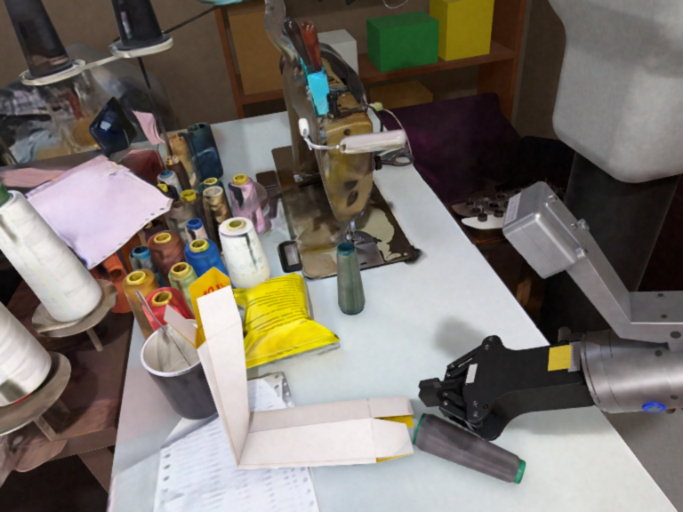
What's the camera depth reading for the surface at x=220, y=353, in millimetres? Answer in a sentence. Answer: The surface at x=220, y=353 has a depth from the camera of 473 mm.
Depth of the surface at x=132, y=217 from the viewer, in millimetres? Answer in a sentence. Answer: The surface at x=132, y=217 has a depth from the camera of 697 mm.
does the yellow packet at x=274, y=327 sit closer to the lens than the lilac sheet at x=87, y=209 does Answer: Yes.
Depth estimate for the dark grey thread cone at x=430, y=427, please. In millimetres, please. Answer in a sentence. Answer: The distance between the lens and the dark grey thread cone at x=430, y=427 is 503 mm.
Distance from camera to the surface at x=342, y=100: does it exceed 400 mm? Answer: Yes.
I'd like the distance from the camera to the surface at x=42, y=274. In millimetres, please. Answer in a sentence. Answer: The camera sees the surface at x=42, y=274 at a depth of 558 mm.
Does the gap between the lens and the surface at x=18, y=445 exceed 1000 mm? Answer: No.
